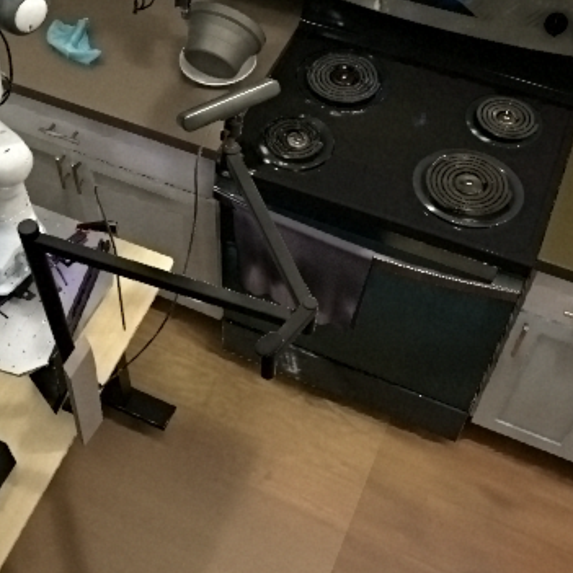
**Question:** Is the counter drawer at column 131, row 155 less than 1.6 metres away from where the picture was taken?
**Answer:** Nope

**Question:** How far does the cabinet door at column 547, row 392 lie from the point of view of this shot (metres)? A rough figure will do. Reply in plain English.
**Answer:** Approximately 2.3 metres.

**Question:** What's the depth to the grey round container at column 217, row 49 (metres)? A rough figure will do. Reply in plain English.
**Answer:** The depth is 2.1 metres.

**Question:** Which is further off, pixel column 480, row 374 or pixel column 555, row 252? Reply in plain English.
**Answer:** Pixel column 480, row 374 is the farther one.

